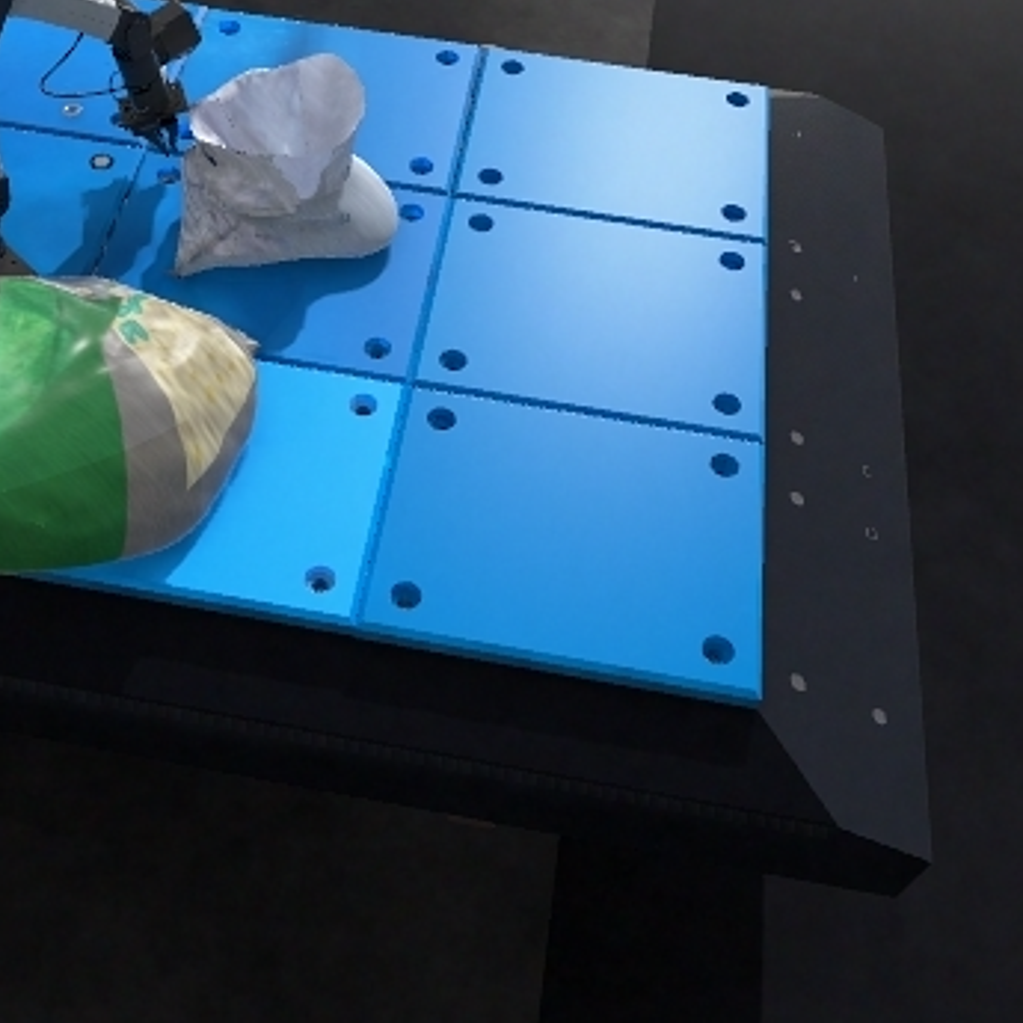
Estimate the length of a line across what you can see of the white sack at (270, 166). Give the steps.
Actual size ~ 28.5 cm
Edge pixels: (259, 68), (282, 260)
Size in pixels = sqrt((282 - 259)**2 + (260 - 68)**2) = 193 px
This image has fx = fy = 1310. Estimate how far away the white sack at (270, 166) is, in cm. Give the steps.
Distance = focal length * actual size / size in pixels = 1310 * 28.5 / 193 = 193.4 cm
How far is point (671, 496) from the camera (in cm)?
175.0
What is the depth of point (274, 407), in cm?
181.5
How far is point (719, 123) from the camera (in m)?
2.21
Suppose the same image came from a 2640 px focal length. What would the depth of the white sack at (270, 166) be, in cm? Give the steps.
Distance = focal length * actual size / size in pixels = 2640 * 28.5 / 193 = 389.8 cm
